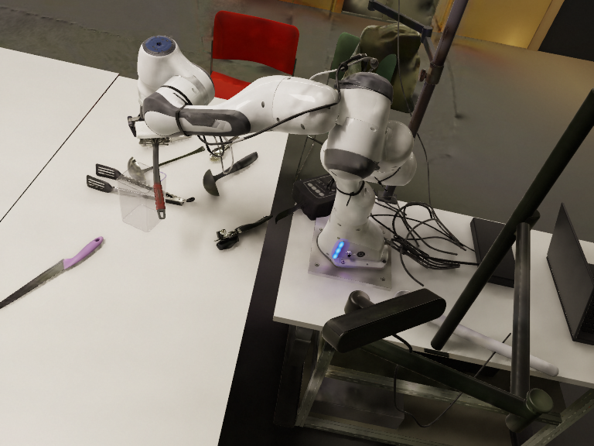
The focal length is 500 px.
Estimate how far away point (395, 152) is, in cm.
103.2
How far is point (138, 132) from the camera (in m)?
1.152
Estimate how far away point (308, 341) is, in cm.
185.4
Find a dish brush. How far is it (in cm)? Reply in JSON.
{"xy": [161, 201], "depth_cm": 132.4}
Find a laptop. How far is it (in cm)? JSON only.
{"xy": [571, 275], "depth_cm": 146.5}
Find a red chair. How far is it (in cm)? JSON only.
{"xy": [248, 32], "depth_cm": 273.3}
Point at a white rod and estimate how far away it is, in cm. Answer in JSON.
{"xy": [495, 344], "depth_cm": 135.7}
